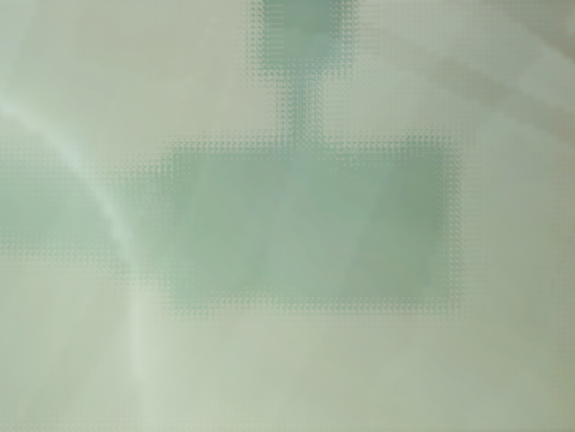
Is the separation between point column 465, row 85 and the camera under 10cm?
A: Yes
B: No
B: No

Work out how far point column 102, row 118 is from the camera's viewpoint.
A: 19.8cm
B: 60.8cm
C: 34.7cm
A: 19.8cm

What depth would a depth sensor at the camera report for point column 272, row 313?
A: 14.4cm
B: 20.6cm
B: 20.6cm

